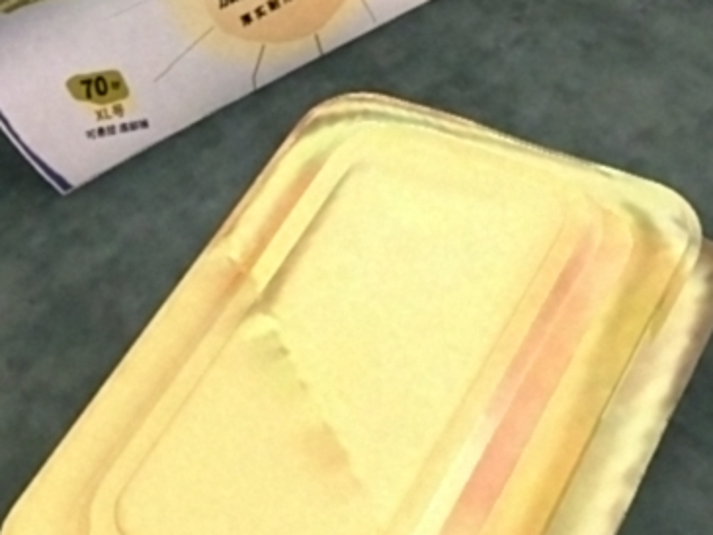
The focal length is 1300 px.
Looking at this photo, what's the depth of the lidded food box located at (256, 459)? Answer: 32.9 cm
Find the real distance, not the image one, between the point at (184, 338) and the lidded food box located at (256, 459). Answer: 5.3 cm
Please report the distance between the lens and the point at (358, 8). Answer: 49.5 cm
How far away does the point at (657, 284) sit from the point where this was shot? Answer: 36.1 cm
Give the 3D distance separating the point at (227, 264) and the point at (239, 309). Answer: 2.3 cm
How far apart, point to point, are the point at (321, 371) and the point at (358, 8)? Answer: 19.7 cm
